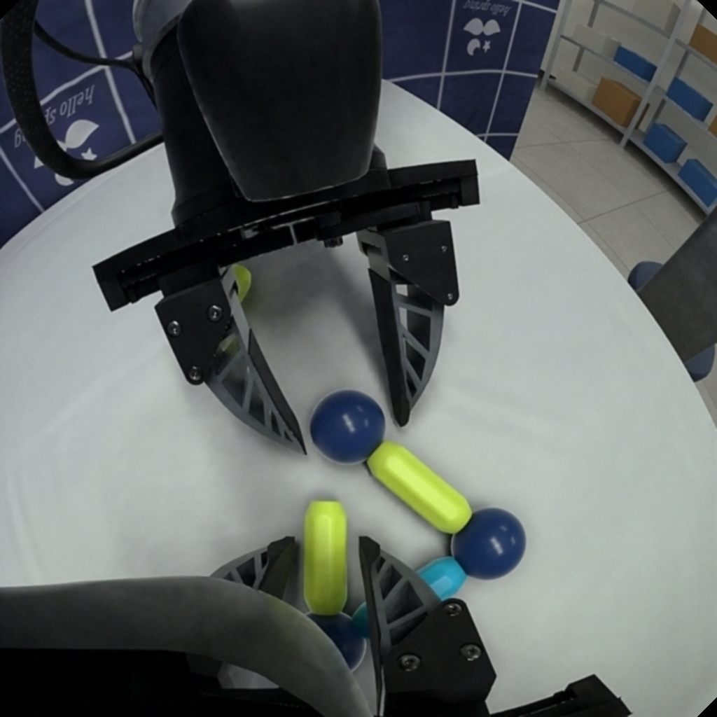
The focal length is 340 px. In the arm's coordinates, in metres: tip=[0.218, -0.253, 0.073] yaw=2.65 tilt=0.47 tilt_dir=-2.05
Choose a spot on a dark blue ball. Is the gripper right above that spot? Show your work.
Dark blue ball: pixel (346, 427)
Going straight down, the gripper lands at: (328, 550)
Offset right in the image ~ 0.009 m
Offset up in the image ~ 0.055 m
Image right, in the arm's axes = (cos(yaw), sin(yaw)) = (cos(2.65), sin(2.65)) = (-0.882, 0.472)
Image up, in the arm's axes = (-sin(yaw), cos(yaw)) = (-0.472, -0.882)
Move = offset right * image right + offset up * image up = 0.009 * (-0.882, 0.472) + 0.055 * (-0.472, -0.882) = (-0.034, -0.044) m
Target = tip + move = (0.218, -0.253) + (-0.034, -0.044) = (0.184, -0.297) m
Length of the move = sqrt((-0.034)**2 + (-0.044)**2) = 0.056 m
Lined up (within 0.02 m)? 0.056 >= 0.02, so no
